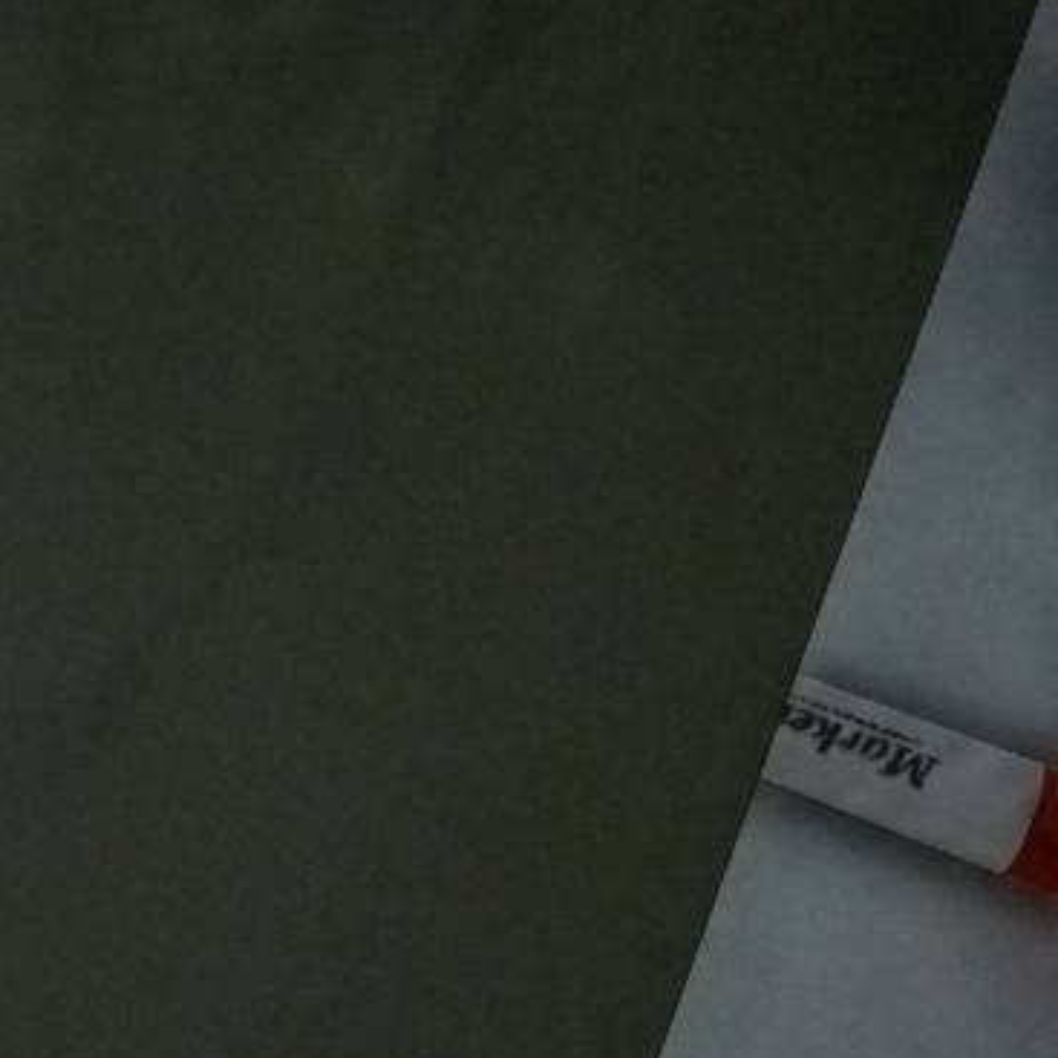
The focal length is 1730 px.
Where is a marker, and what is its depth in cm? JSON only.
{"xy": [921, 765], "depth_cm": 29.7}
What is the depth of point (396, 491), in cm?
13.1
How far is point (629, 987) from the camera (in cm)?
12.0
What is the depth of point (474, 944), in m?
0.12
